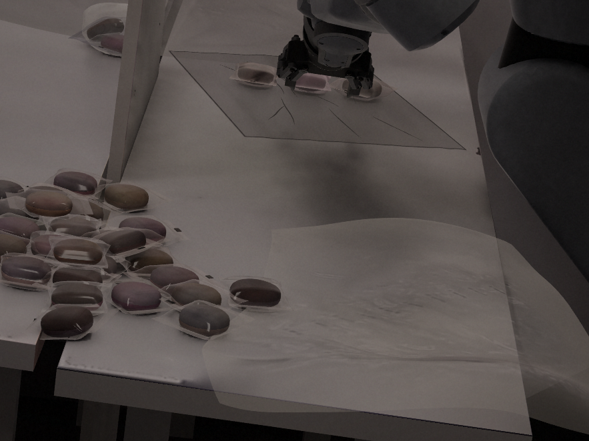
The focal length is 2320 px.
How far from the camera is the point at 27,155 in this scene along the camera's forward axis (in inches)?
96.74

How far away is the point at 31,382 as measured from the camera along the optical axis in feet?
11.880

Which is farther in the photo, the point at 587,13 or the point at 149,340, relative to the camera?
the point at 587,13

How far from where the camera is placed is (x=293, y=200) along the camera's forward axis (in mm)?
2458

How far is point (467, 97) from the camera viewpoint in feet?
9.798

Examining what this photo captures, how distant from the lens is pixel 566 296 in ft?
11.766

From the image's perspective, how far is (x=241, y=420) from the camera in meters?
1.930

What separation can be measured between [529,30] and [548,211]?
19.4 centimetres

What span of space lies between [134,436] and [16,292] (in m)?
0.166

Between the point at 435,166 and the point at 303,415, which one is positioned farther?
the point at 435,166

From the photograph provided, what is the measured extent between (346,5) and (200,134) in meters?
0.522

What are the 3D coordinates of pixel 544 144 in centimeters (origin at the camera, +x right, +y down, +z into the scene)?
(26.3, -8.0, 243.2)

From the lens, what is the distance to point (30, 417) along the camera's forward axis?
3.551 metres

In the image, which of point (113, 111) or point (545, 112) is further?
point (113, 111)

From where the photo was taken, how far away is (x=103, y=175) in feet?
8.018

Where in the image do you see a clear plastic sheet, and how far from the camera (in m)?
[425,323], 2.101 m

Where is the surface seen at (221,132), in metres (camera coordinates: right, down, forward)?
(-0.085, -0.102, 2.668)

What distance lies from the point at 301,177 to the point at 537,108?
28.3 centimetres

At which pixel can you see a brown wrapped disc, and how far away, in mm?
(93, 320), 1982 mm

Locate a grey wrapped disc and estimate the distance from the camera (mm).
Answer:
(189,316), 2028 mm
